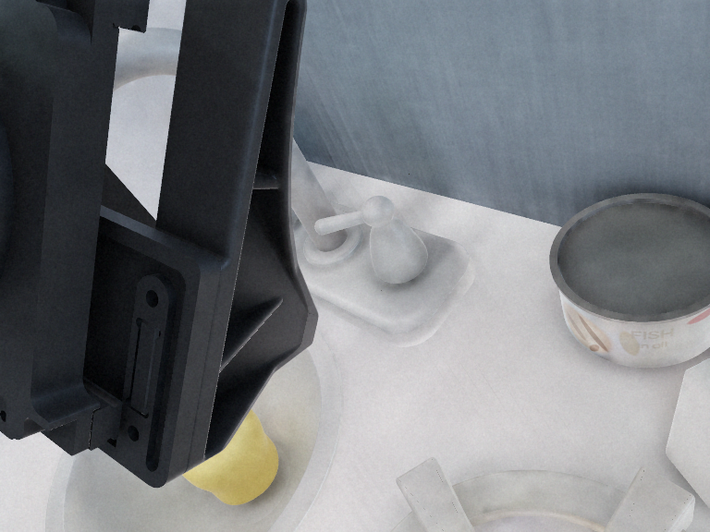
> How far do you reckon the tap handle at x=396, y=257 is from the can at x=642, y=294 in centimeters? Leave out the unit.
10.6
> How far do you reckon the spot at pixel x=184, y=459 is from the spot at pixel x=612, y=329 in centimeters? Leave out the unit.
15.7
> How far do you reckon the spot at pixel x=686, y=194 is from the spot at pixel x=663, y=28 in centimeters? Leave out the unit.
7.0
